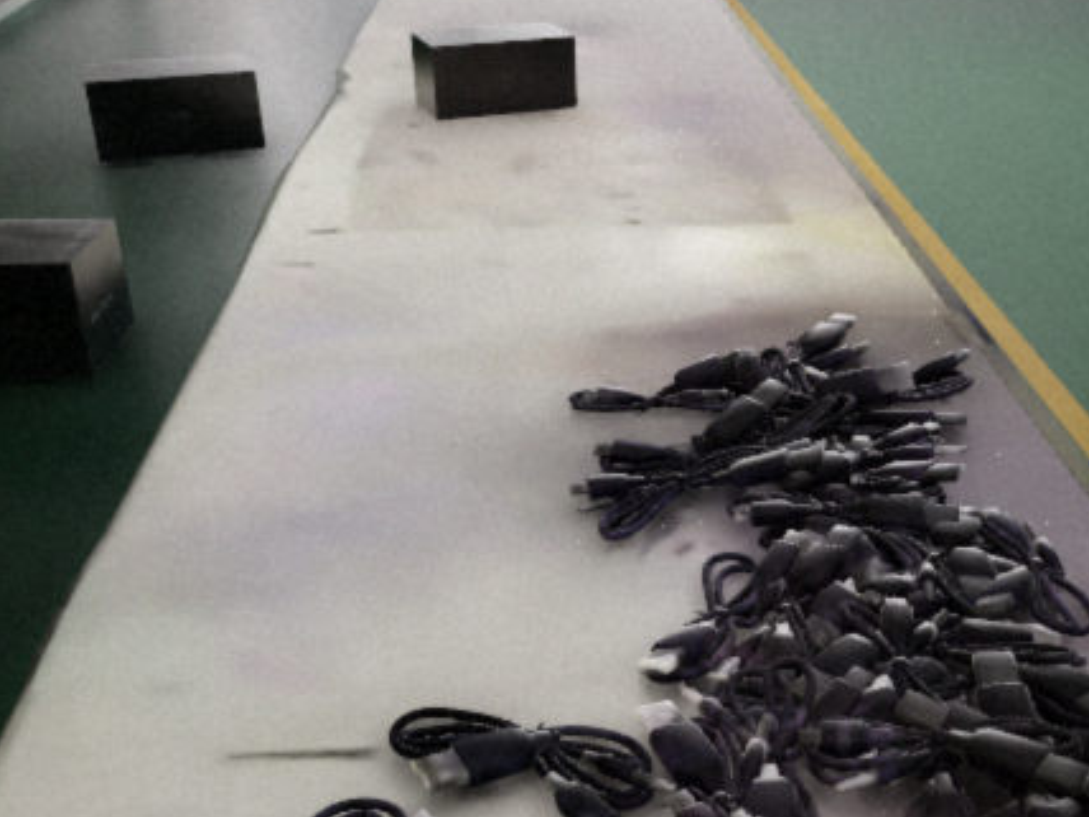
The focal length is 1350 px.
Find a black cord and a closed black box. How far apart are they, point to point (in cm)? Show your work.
Black cord: pixel (899, 449), depth: about 53.0 cm
Closed black box: pixel (156, 123), depth: about 97.0 cm
Gap across the image: about 51.5 cm
Depth gap = 97.0 - 53.0 = 44.0 cm
Total distance = sqrt(gap across the image^2 + depth gap^2) = sqrt(51.5^2 + 44.0^2) = 67.7 cm
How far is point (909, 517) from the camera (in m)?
0.48
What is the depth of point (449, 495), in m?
0.53
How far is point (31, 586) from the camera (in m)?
0.48
